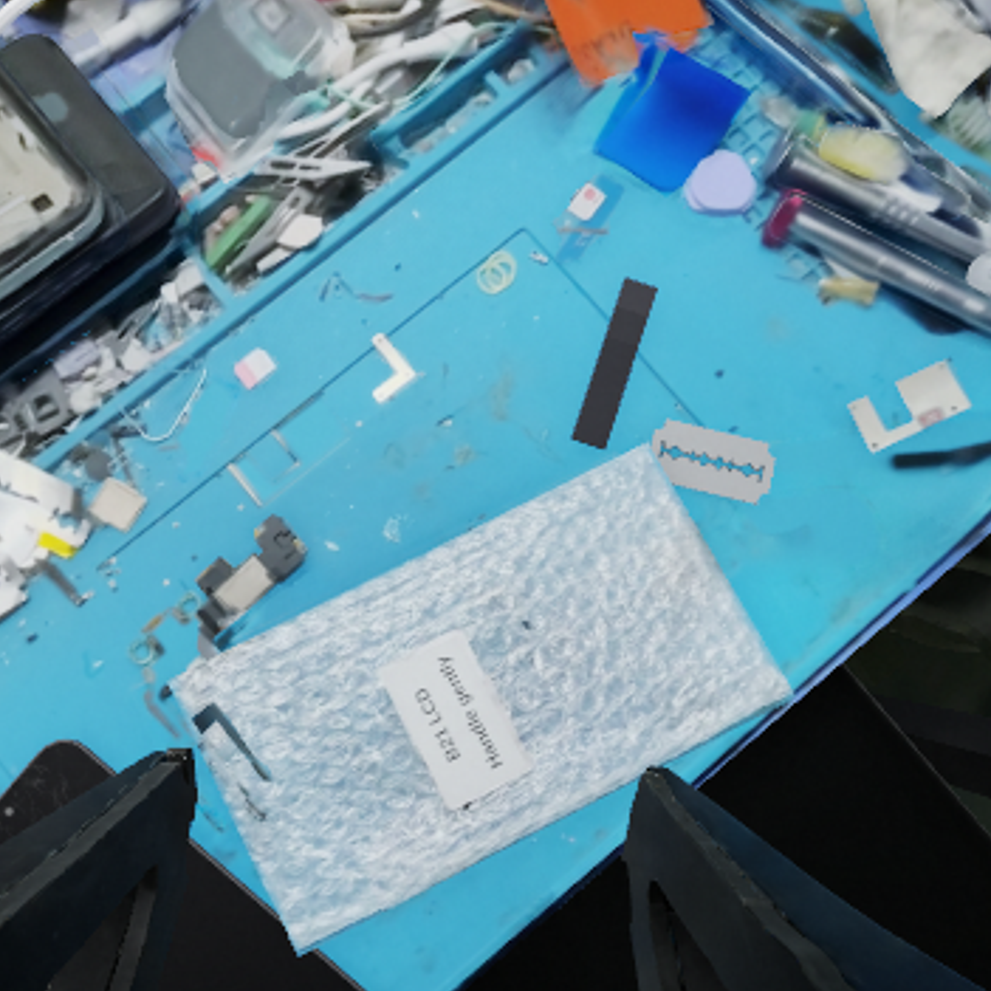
The in-plane displacement between the gripper axis and the spot at pixel [904, 393] amounts to 160 mm right and 17 mm up.
The approach-axis offset between the TCP and the silver razor blade at [701, 441] is 155 mm.
To line up with the silver razor blade at [701, 441], the gripper must shift right.
The left-right offset of the spot at pixel [368, 597] with respect to the end effector is 20 mm left.
